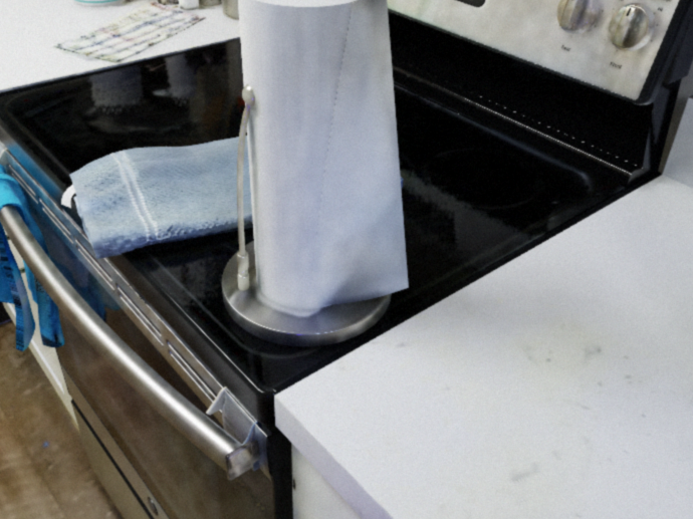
Question: Which one is more distant from the lens: the light blue towel located at 152,189 or the white striped cloth located at 112,39?
Answer: white striped cloth

Question: Is it the case that the paper towel roll located at 235,298 is closer to the camera than the point at 16,305?
Answer: Yes

Question: Let me know the depth of the point at 133,1. Report lengths in centimeters. Just the number.
Answer: 143.0

Question: What depth does the camera see the point at 178,437 at? Report lengths in centimeters. Just the number.
Answer: 87.5

Question: What's the range from the camera to the point at 117,35? Report lengths in centimeters. Just the number.
Answer: 125.2

Question: hey which is further back, the point at 361,496 or the point at 80,165
Answer: point at 80,165

Question: Find the depth of the point at 385,365. Report lengths in centimeters. Just the number.
Answer: 61.3

